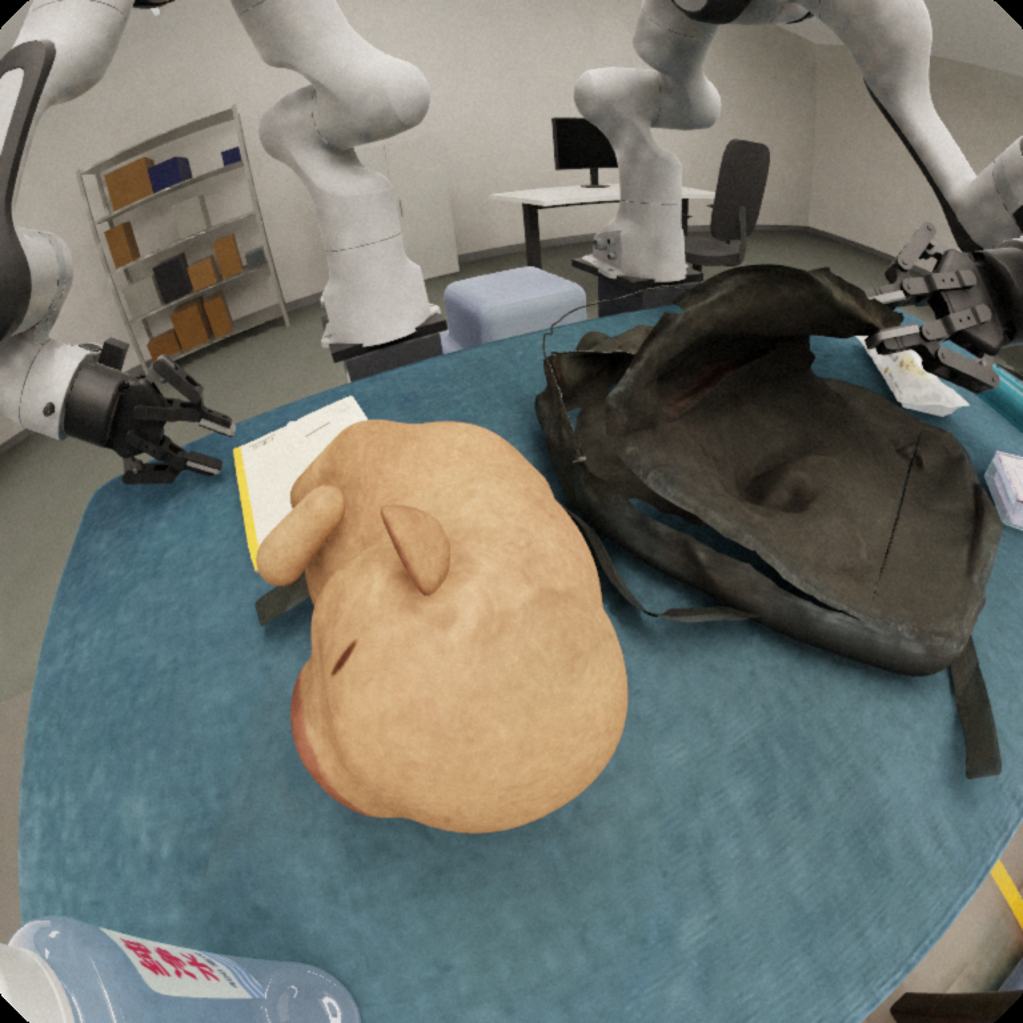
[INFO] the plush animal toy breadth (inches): 3.7
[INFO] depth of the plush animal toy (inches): 5.0
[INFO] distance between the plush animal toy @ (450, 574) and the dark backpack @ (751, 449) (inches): 11.0
